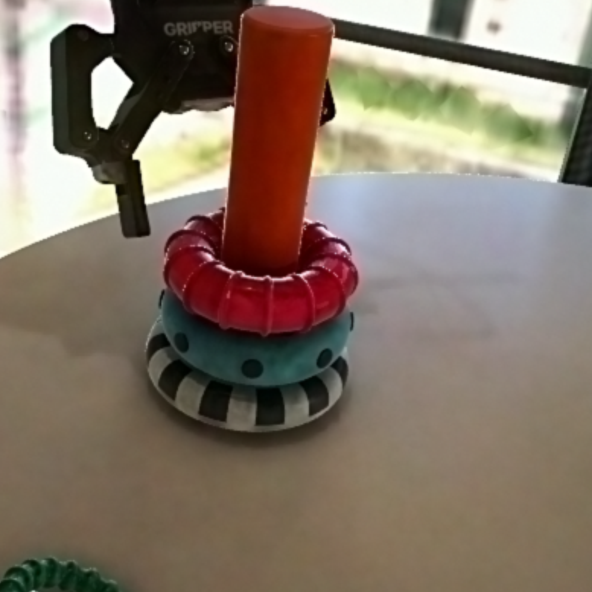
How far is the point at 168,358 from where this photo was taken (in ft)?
1.422

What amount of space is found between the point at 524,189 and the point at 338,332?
352 mm

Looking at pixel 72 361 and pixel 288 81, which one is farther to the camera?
pixel 72 361

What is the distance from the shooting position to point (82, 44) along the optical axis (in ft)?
1.311

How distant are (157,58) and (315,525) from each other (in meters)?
0.232

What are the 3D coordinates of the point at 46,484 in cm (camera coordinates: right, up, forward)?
(-11.0, -8.3, 38.8)

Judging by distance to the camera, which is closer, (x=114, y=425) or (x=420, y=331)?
(x=114, y=425)

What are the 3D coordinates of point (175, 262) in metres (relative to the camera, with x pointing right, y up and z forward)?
(-0.057, 0.016, 0.411)

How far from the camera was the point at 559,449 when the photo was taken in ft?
1.487

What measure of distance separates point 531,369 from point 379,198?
212 millimetres

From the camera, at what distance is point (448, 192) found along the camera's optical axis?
69.6 centimetres

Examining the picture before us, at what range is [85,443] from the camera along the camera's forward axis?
412 millimetres

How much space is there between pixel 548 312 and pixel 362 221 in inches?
5.83

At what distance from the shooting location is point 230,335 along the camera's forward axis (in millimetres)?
408

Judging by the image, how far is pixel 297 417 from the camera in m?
0.425

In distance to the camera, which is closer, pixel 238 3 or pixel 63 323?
pixel 238 3

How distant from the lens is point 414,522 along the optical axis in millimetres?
399
